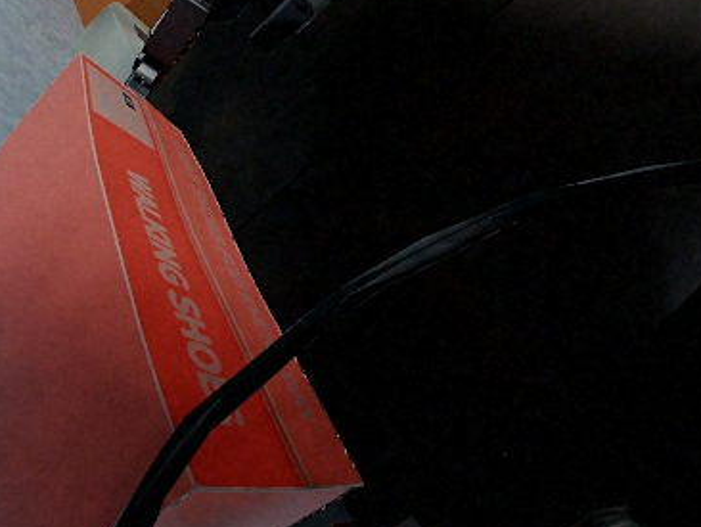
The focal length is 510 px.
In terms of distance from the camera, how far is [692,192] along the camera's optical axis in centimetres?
34.5

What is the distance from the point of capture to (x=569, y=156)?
0.392 meters

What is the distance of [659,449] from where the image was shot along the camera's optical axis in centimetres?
57.5

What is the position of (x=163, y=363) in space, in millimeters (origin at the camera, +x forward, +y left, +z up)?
(157, 60, -33)

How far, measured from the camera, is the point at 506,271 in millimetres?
391

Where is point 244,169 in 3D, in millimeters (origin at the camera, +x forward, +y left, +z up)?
(517, 110, 97)

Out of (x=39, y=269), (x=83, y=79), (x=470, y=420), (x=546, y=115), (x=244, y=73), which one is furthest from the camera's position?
(x=244, y=73)

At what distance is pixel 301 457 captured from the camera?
0.609 ft

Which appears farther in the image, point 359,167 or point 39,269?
point 359,167

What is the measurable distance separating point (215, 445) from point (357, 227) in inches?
12.47

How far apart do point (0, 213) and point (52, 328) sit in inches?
4.79

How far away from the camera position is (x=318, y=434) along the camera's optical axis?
0.214m

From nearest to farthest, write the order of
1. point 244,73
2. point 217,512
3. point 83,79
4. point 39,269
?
point 217,512 < point 39,269 < point 83,79 < point 244,73

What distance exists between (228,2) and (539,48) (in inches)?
11.09

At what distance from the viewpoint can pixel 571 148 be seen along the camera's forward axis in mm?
393

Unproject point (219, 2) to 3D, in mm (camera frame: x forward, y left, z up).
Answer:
(386, 110, 221)

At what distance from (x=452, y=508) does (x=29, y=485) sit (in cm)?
62.5

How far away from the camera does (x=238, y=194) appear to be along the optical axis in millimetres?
511

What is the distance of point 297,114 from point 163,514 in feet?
1.448

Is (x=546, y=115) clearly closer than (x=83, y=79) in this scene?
No

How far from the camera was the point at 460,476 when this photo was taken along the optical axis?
1.191ft

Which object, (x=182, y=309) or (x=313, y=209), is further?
(x=313, y=209)

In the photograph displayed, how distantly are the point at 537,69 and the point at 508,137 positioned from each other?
7.5 cm
